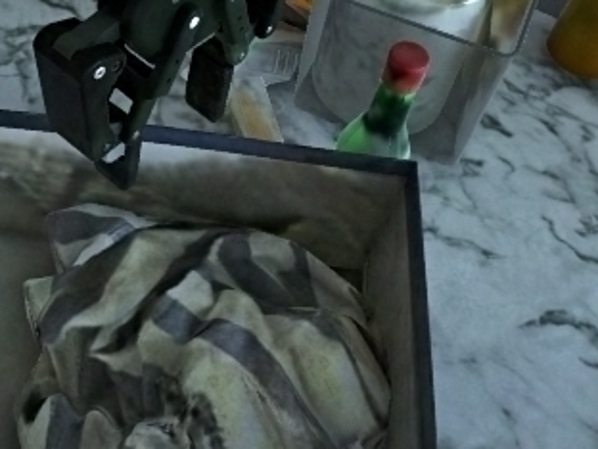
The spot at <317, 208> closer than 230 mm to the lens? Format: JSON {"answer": false}
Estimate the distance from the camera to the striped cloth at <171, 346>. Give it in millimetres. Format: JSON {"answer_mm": 504}
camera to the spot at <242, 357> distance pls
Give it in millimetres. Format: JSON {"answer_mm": 491}
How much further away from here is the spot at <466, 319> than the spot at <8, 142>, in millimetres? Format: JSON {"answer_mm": 103}
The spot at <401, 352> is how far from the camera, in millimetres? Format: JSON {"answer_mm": 514}
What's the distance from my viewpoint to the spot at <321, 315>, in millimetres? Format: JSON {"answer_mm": 513}
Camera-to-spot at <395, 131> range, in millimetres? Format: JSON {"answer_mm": 550}
